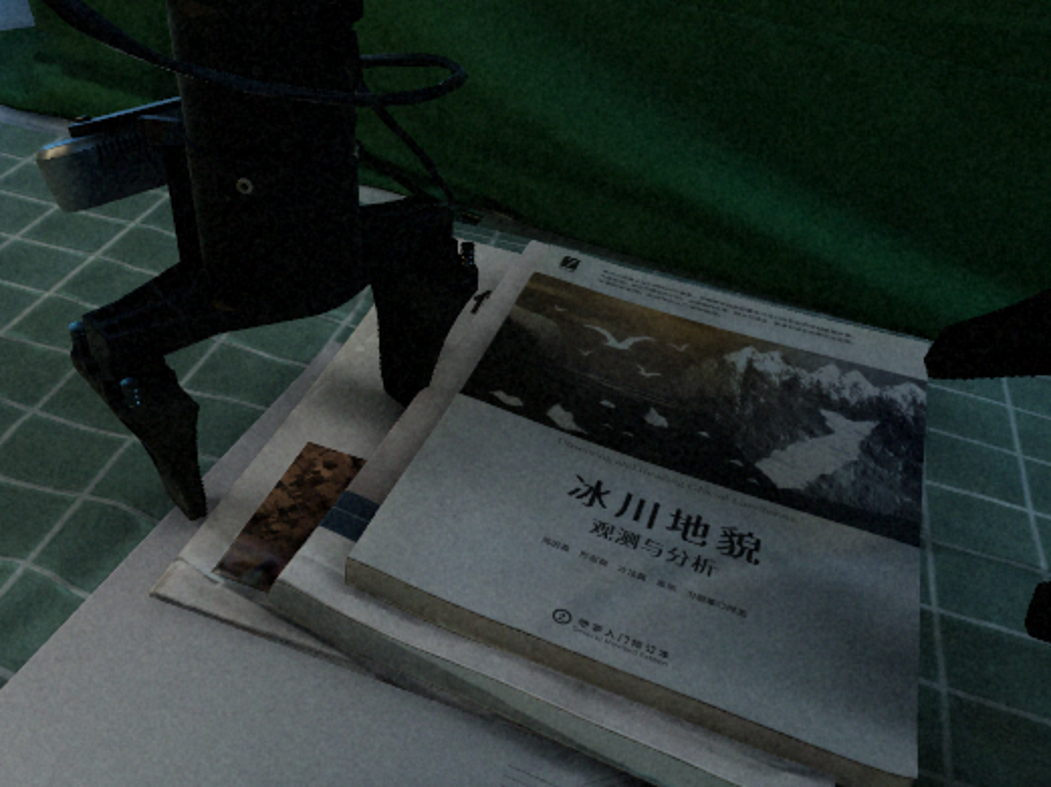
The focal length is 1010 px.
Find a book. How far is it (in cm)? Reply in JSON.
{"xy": [610, 501], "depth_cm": 38.2}
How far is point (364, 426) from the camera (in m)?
0.443
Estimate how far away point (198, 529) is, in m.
0.387
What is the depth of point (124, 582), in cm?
36.7
